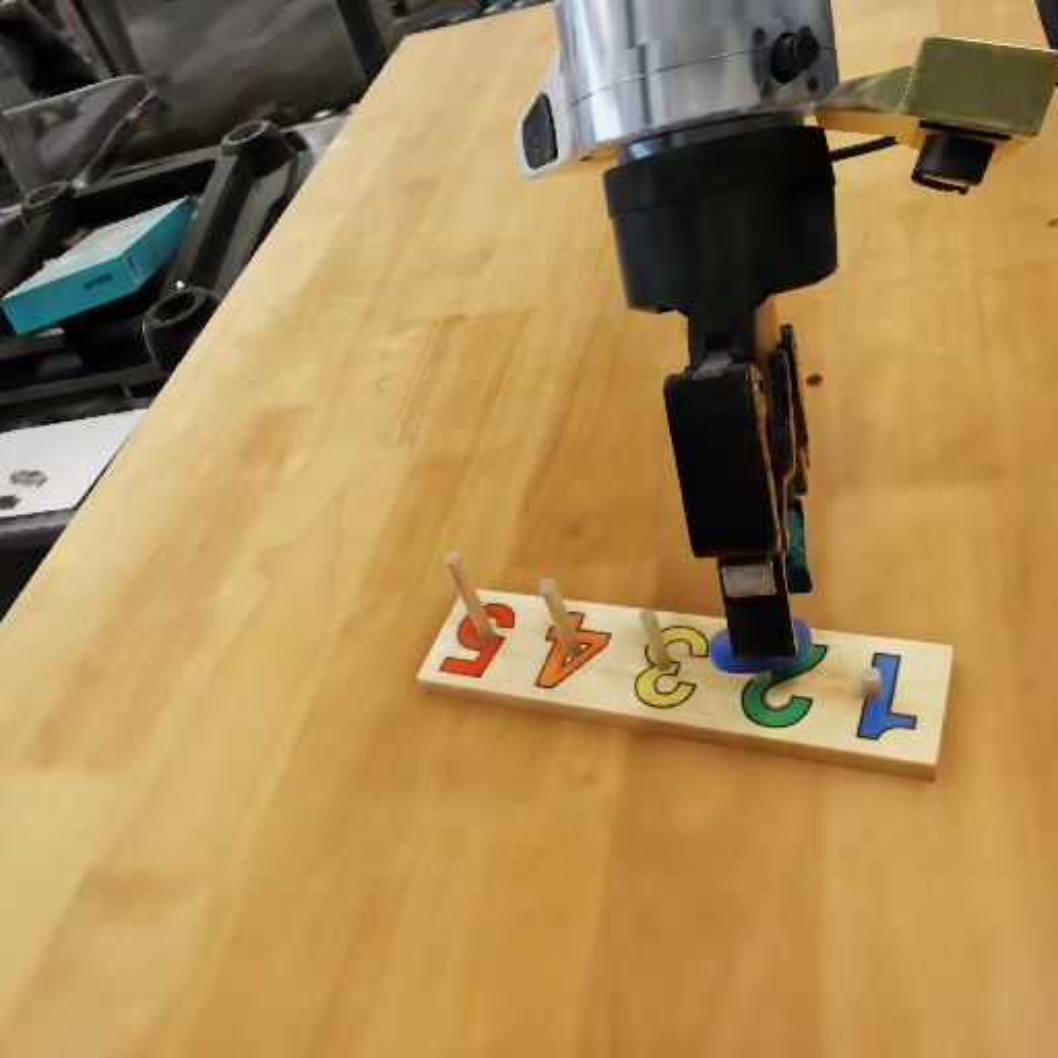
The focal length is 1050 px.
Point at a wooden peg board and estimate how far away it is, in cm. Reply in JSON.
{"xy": [891, 682], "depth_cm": 39.2}
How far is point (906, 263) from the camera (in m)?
0.596
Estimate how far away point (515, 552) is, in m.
0.517
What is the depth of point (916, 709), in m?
0.382
